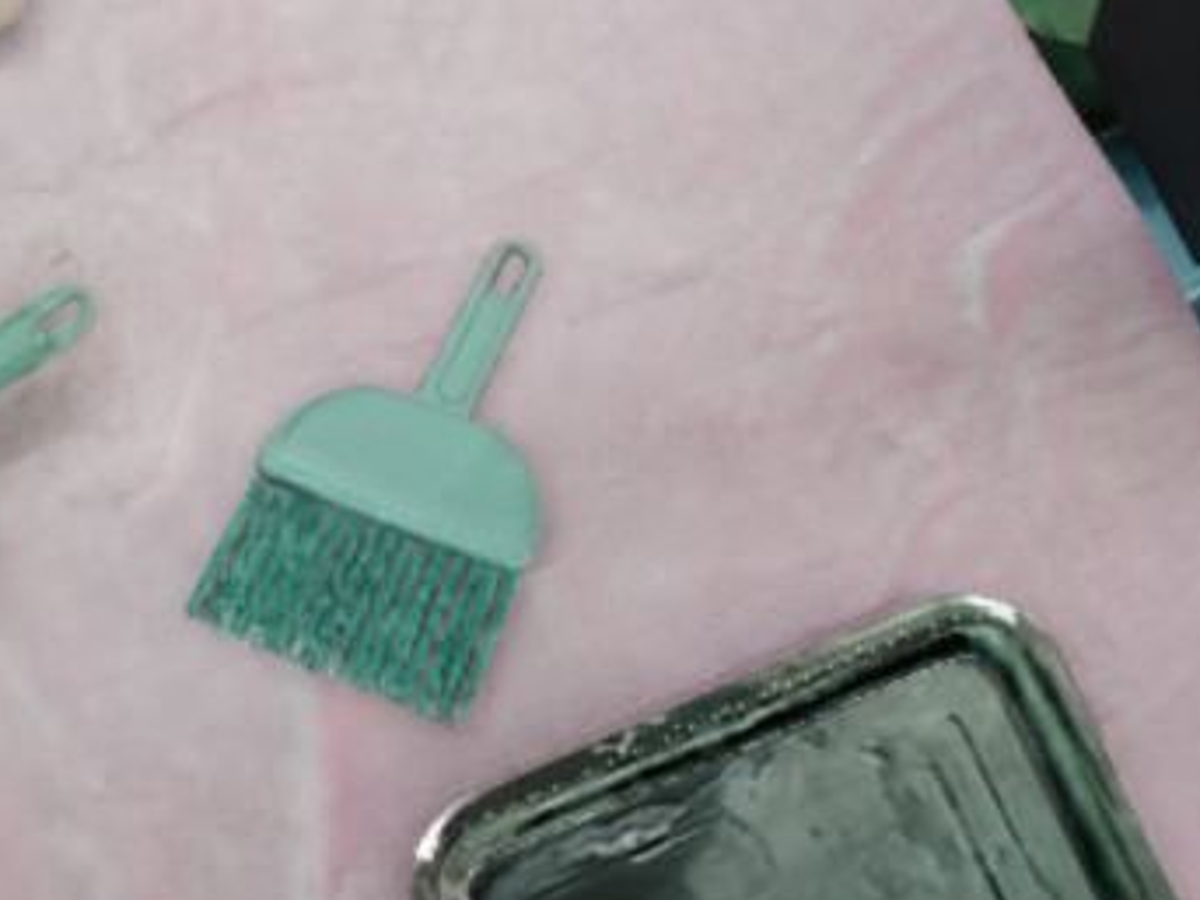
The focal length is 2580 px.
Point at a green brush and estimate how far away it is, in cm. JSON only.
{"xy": [397, 439], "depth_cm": 103.5}
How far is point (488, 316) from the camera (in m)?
1.048
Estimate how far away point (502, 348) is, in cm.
104.3
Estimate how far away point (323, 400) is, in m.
1.043
